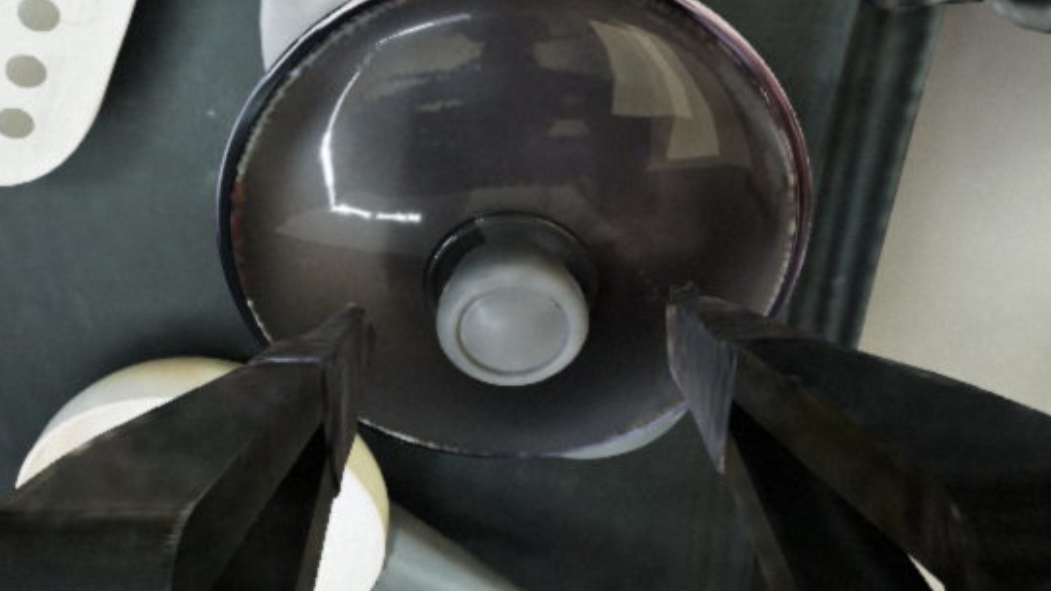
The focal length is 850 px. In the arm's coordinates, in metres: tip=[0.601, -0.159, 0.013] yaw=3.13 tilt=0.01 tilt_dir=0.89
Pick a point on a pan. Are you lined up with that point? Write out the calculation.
Pan: at (384, 564)
Going straight down, the gripper lands at: (512, 280)
Gap right in the picture ≈ -0.042 m
Gap up in the picture ≈ -0.147 m
Picture right, in the arm's axes = (cos(yaw), sin(yaw)) = (cos(3.13), sin(3.13)) = (-1.000, 0.012)
Picture up, in the arm's axes = (-sin(yaw), cos(yaw)) = (-0.012, -1.000)
Move = gap right × picture right + gap up × picture up = -0.042 × (-1.000, 0.012) + (-0.147) × (-0.012, -1.000) = (0.044, 0.146) m
New position = tip + move = (0.601, -0.159) + (0.044, 0.146) = (0.645, -0.013) m
Length of the move = √(0.044² + 0.146²) = 0.152 m
Lined up (within 0.02 m)? 0.152 ≥ 0.02, so no
